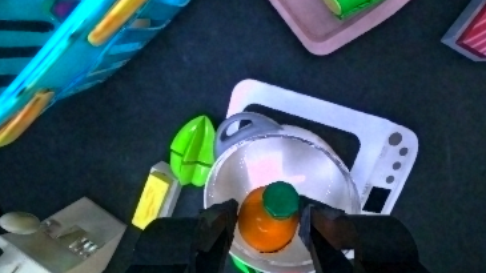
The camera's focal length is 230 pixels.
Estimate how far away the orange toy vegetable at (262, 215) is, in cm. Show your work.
True span ≈ 3.4 cm
Endpoints: (238, 214), (298, 217)
Span in pixels = √((298 - 238)² + (217 - 214)²) = 60 px
Depth = focal length × true span / span in pixels = 230 × 3.4 / 60 = 13.0 cm
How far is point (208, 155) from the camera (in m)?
0.24
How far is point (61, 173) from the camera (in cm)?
32.8
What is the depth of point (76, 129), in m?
0.31
